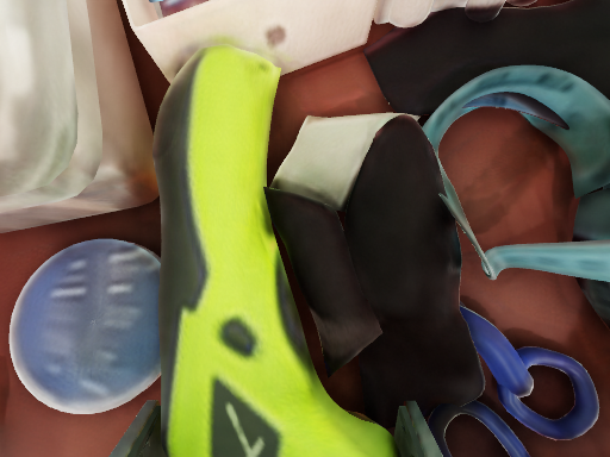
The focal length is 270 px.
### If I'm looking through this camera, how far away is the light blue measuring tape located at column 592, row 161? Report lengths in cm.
Approx. 11.4 centimeters.

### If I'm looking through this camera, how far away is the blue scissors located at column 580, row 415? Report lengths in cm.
Approx. 10.6 centimeters.

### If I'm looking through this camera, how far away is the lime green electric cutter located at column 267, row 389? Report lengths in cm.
Approx. 8.1 centimeters.

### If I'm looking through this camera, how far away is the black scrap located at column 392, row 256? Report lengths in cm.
Approx. 9.6 centimeters.

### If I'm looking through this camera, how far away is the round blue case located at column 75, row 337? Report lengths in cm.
Approx. 11.2 centimeters.

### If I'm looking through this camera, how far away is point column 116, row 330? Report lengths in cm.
Approx. 11.3 centimeters.

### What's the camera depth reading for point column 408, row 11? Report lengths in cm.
Approx. 13.1 centimeters.

